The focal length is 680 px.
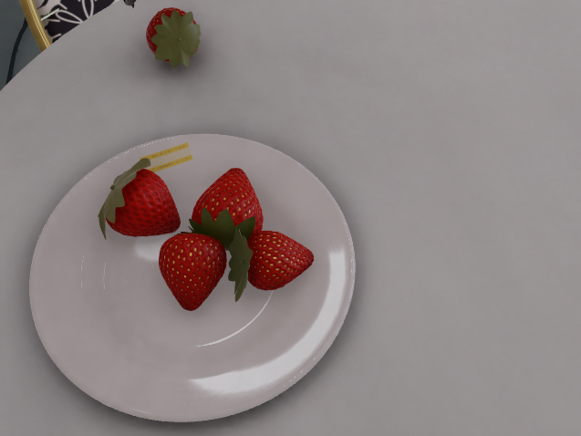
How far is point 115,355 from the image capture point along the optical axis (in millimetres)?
310

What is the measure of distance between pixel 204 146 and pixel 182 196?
31mm

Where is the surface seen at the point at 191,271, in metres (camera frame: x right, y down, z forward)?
(-0.046, 0.025, 0.315)

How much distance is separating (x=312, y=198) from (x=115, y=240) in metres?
0.103

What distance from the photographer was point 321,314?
1.051ft

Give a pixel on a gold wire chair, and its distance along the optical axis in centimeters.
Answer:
[42, 33], 63.9 centimeters

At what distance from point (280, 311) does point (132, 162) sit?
0.379 feet

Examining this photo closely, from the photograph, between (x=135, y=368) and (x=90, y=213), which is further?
(x=90, y=213)

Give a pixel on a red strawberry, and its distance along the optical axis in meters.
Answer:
[151,202], 0.330 meters

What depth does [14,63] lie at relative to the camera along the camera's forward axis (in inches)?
53.45

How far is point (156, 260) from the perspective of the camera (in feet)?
1.130

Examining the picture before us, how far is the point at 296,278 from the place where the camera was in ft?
1.100

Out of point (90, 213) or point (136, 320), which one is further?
point (90, 213)

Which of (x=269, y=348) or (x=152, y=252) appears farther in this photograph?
(x=152, y=252)

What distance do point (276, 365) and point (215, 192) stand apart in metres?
0.087

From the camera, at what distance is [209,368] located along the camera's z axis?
30.8 cm

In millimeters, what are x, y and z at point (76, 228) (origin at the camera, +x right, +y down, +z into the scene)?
(-108, 5, 345)

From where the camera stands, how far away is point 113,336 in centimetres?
31.8

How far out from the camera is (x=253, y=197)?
33.6 centimetres
